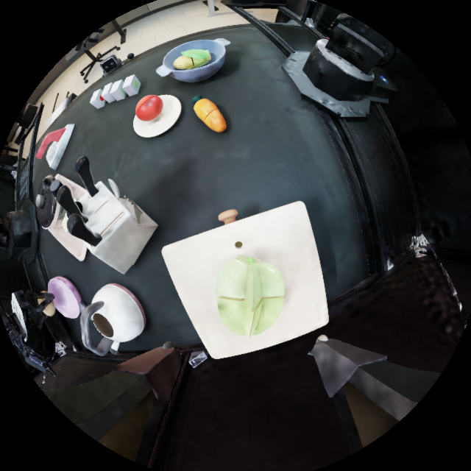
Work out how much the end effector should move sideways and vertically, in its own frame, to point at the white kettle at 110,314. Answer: left 220 millimetres / down 90 millimetres
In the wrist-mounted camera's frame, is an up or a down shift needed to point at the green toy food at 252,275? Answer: up
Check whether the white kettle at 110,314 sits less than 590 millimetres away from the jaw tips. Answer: yes
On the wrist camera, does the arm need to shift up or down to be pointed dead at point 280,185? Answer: up
